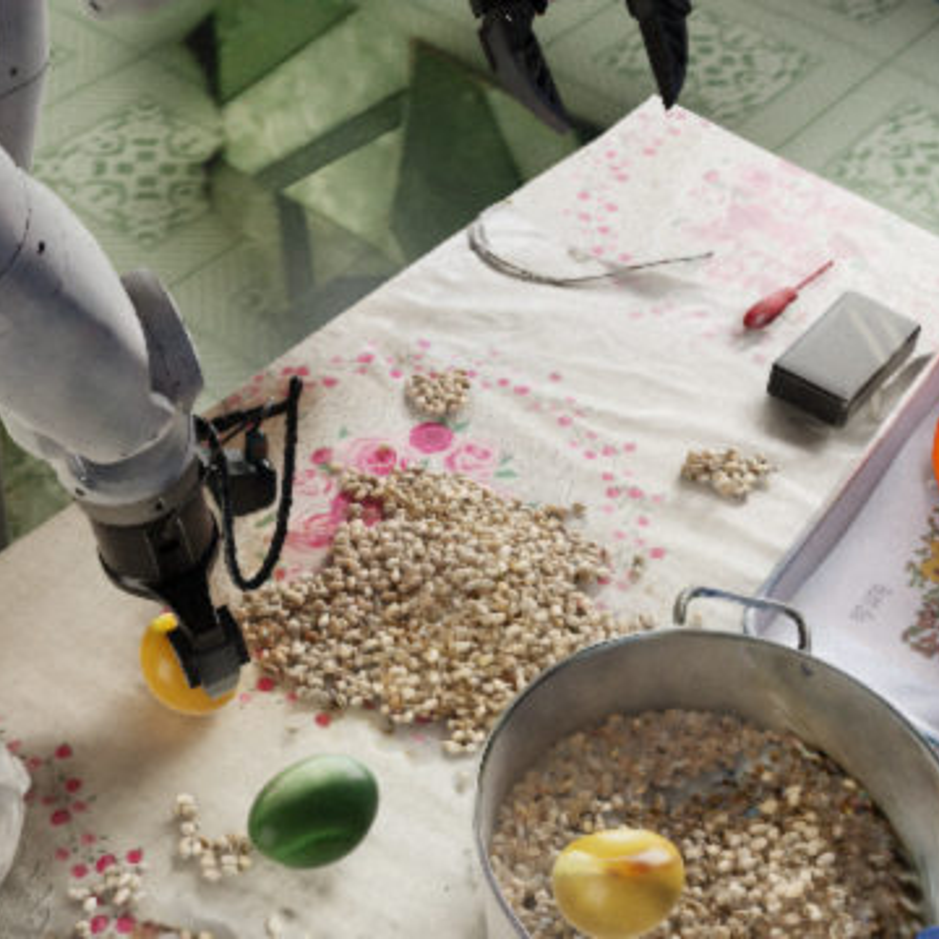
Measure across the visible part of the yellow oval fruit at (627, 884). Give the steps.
Real size ≈ 7.3 cm
Edges: (550, 884), (683, 884)
Size in the image = 683 - 550 = 133 px
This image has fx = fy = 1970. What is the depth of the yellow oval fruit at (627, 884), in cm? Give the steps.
Depth = focal length · real size / size in the image = 1970 · 7.3 / 133 = 108.1 cm
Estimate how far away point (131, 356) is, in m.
0.969
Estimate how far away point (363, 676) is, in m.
1.304
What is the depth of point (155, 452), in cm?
109.4
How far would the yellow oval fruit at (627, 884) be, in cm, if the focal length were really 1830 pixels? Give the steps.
Depth = focal length · real size / size in the image = 1830 · 7.3 / 133 = 100.4 cm
